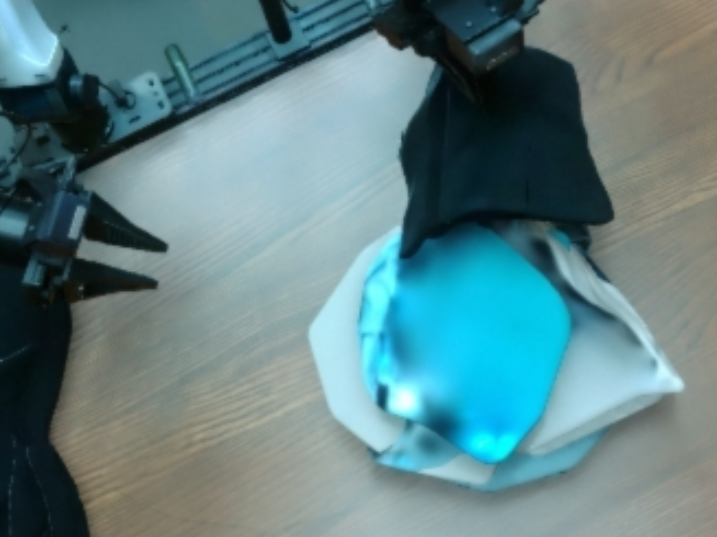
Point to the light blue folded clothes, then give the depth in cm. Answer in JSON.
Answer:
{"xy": [505, 323], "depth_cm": 78.3}

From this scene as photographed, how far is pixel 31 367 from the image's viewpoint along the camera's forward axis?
0.934 metres

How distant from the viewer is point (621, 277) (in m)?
0.899

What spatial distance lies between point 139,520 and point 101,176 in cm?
39.1

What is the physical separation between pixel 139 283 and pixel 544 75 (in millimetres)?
405

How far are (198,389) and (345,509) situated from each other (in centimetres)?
19.1

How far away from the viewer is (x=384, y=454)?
0.797m

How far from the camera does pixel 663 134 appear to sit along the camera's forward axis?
37.37 inches

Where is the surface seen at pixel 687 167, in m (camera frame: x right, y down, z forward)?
(0.335, -0.105, 0.933)

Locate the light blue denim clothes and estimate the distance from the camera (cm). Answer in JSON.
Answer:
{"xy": [503, 476], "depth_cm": 79.3}

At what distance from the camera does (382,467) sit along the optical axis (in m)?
0.861

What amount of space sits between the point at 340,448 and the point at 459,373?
167mm

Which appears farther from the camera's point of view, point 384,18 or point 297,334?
point 297,334

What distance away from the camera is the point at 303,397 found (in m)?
0.895

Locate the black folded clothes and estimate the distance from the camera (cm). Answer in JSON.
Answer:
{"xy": [536, 97], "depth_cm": 77.2}

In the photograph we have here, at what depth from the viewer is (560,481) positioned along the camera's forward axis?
0.838 metres

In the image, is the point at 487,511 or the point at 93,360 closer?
the point at 487,511

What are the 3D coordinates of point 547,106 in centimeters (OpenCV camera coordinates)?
(16.1, -14.1, 77.1)

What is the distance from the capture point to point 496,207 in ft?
2.345

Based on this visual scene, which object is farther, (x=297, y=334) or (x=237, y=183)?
(x=237, y=183)
